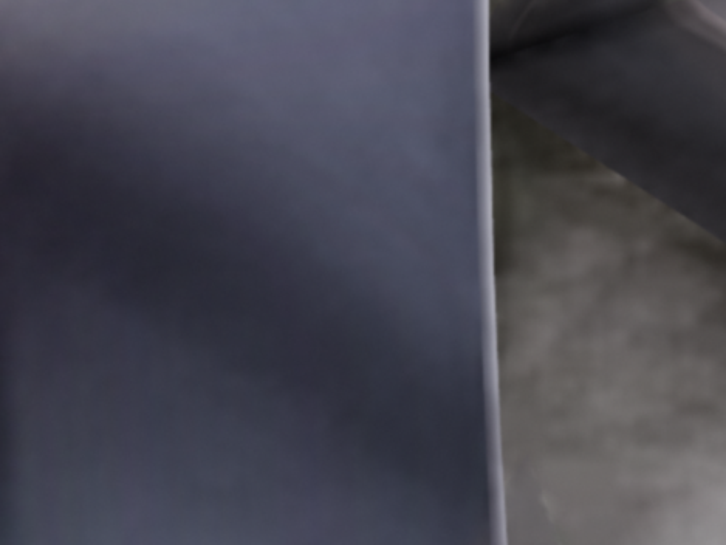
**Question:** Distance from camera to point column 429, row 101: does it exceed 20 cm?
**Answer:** No

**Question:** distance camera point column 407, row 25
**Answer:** 11 cm

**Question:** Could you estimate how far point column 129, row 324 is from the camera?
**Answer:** 11 cm

